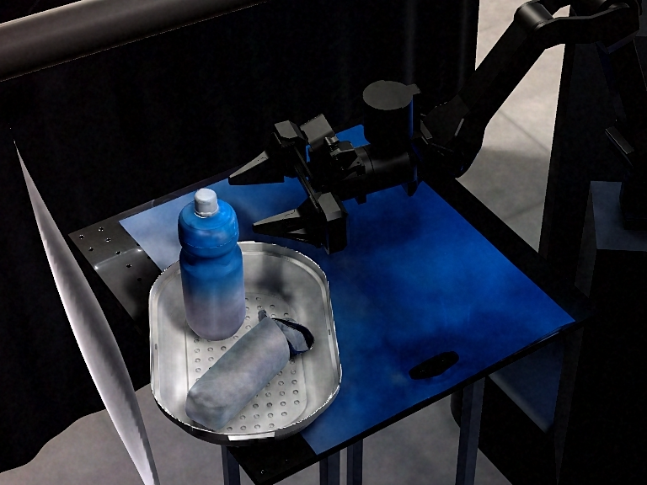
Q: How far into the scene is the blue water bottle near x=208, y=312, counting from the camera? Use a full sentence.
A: In this image, the depth of the blue water bottle near x=208, y=312 is roughly 5.6ft.
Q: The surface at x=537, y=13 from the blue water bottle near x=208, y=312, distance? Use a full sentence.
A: The vector from the surface at x=537, y=13 to the blue water bottle near x=208, y=312 has a length of 1.7ft.
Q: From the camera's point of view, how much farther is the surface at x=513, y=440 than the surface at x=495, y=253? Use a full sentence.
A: With the surface at x=495, y=253 set to zero depth, the surface at x=513, y=440 sits at 1.7ft.
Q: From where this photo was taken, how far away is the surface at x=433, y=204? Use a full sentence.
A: Measured from the camera, the surface at x=433, y=204 is 6.4ft away.
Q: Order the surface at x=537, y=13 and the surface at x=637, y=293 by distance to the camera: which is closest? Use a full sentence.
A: Measured from the camera, the closer of the surface at x=537, y=13 and the surface at x=637, y=293 is the surface at x=537, y=13.
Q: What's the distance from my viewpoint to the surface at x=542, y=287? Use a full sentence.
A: The camera is separated from the surface at x=542, y=287 by 6.0ft.
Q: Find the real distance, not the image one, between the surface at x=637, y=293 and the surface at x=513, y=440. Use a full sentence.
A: Going straight from the surface at x=637, y=293 to the surface at x=513, y=440 covers 1.8ft.
